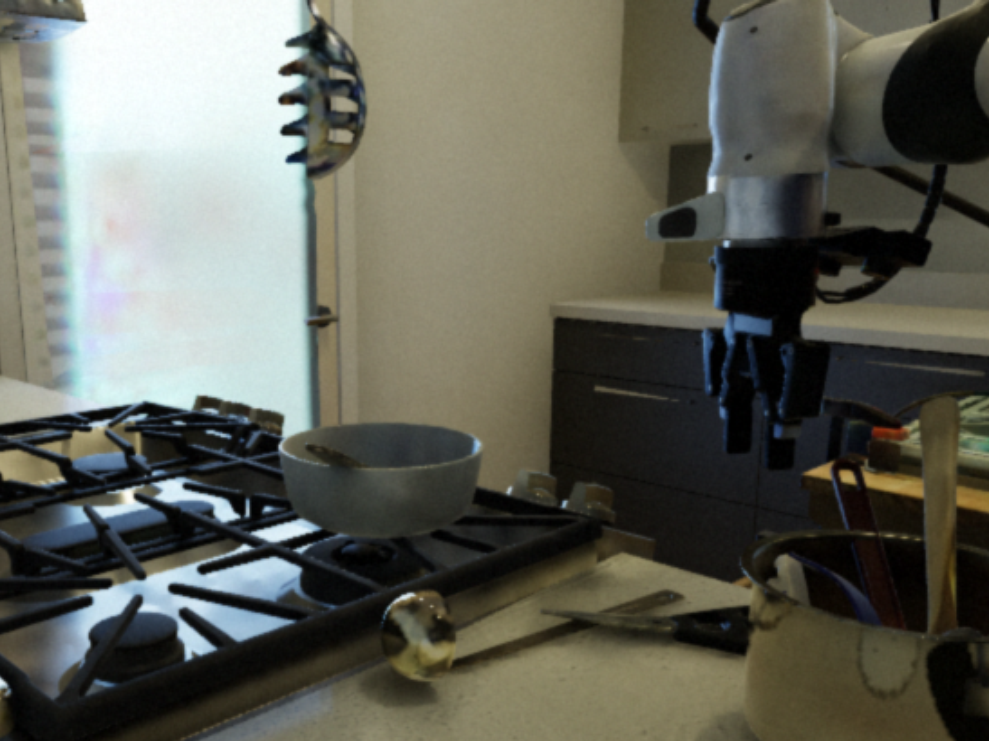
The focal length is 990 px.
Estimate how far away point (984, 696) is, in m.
0.483
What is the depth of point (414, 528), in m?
0.798
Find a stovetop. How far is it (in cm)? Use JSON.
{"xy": [228, 463], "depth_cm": 106.1}
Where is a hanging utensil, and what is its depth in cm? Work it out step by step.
Position in the image: (319, 62)
Edge pixels: (322, 18), (322, 178)
Apparent size = 178 - 18 = 160 px
Actual size ≈ 9.5 cm
Distance from the camera = focal length * actual size / apparent size = 990 * 9.5 / 160 = 58.8 cm
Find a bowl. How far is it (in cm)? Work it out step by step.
Position in the image: (391, 501)
Edge pixels: (283, 480), (477, 480)
Apparent size = 477 - 283 = 194 px
Actual size ≈ 16.2 cm
Distance from the camera = focal length * actual size / apparent size = 990 * 16.2 / 194 = 82.7 cm
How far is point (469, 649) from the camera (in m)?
0.711
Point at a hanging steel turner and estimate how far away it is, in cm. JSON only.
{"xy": [53, 17], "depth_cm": 46.7}
